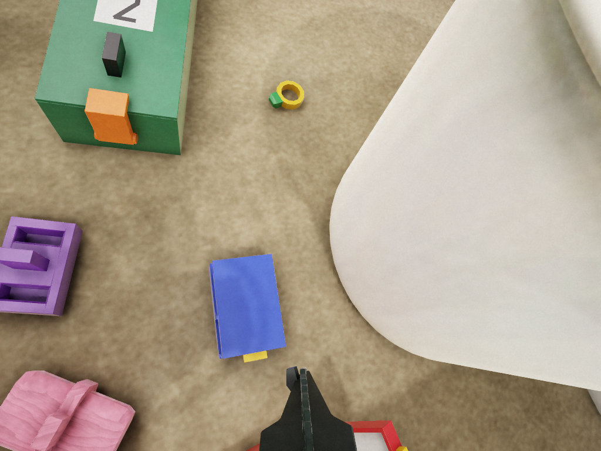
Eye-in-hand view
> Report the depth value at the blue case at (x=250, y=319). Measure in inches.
Maybe 10.2 inches.
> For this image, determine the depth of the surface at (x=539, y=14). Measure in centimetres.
Estimated at 10.3 centimetres.
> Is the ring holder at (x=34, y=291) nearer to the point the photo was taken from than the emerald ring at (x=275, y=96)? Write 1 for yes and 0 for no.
1
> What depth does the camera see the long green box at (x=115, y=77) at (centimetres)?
Its depth is about 26.1 centimetres.
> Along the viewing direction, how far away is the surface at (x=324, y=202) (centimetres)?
Around 33.6 centimetres.
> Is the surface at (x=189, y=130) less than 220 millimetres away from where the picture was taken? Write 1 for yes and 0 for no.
0
